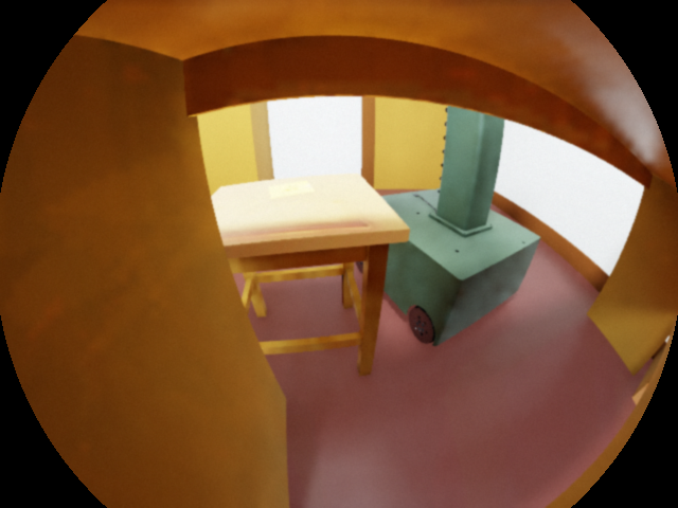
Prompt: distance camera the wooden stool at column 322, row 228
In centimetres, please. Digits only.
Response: 36.0

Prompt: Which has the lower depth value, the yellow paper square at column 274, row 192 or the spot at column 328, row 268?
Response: yellow paper square at column 274, row 192

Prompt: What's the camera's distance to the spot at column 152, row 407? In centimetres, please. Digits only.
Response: 10.4

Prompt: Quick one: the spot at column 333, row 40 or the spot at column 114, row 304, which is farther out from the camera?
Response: spot at column 333, row 40

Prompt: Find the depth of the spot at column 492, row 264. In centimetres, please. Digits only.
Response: 54.9

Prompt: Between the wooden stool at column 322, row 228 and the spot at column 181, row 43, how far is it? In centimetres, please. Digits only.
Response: 30.4

